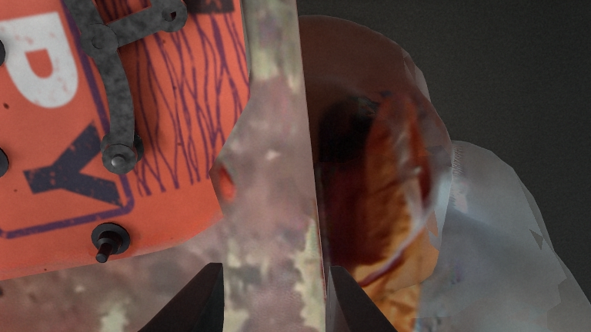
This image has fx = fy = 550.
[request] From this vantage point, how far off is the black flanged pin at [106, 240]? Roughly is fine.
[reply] 0.20 m or so.
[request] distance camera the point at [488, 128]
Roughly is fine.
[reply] Roughly 1.02 m.
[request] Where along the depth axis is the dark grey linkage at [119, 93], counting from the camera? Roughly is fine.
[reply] About 0.17 m from the camera.
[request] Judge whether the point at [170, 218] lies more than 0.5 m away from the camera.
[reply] no
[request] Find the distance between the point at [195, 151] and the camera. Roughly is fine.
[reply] Close to 0.19 m.
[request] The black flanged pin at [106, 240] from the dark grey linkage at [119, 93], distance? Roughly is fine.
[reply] I get 0.06 m.
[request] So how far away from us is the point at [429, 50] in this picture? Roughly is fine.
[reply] Close to 0.95 m.
